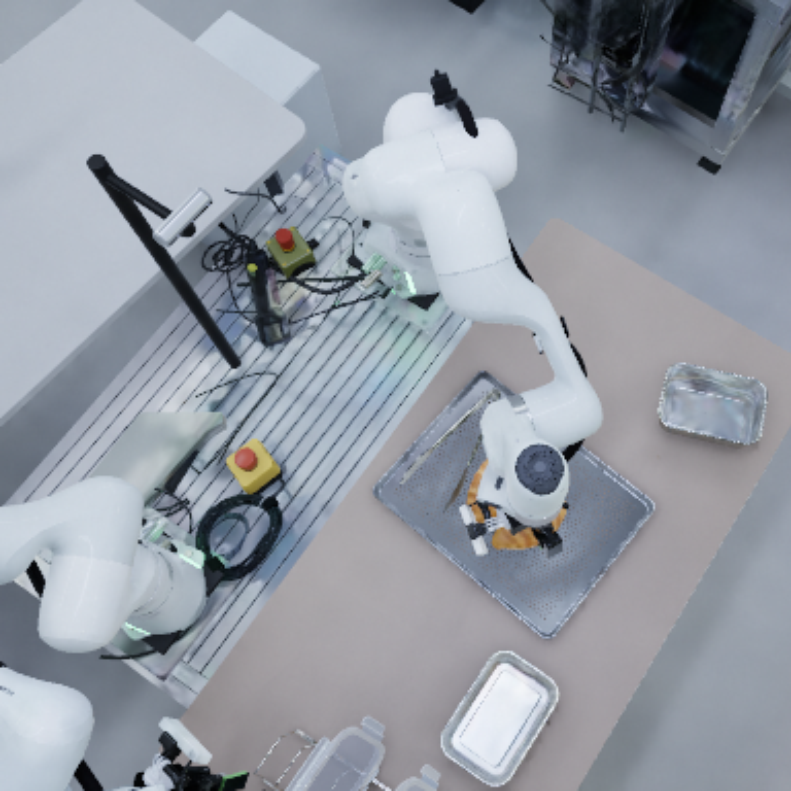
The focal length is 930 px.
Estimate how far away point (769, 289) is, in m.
2.780
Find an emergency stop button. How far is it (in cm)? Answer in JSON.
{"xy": [291, 244], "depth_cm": 188.6}
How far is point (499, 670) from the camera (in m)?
1.551
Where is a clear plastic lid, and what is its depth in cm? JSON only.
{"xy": [359, 761], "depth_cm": 142.2}
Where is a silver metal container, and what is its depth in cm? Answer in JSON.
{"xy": [516, 711], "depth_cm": 152.8}
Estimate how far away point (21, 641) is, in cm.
233.7
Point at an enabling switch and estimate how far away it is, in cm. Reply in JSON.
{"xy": [266, 285], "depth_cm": 190.5}
